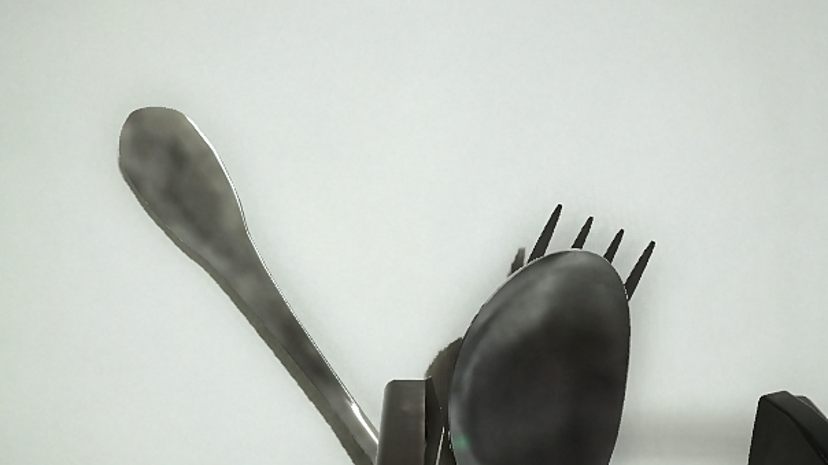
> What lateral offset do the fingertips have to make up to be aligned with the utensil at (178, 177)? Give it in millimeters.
Left: 76 millimeters.
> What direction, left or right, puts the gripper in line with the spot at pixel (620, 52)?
Right.
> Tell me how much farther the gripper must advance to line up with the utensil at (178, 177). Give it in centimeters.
About 5.4 centimeters.
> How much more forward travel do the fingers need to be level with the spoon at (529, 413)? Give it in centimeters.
About 4.2 centimeters.
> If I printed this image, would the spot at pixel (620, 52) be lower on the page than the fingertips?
No.
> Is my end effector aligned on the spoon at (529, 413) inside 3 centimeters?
Yes.
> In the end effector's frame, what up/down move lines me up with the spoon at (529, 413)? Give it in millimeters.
Down: 16 millimeters.
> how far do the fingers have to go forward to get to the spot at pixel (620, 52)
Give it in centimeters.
About 6.2 centimeters.
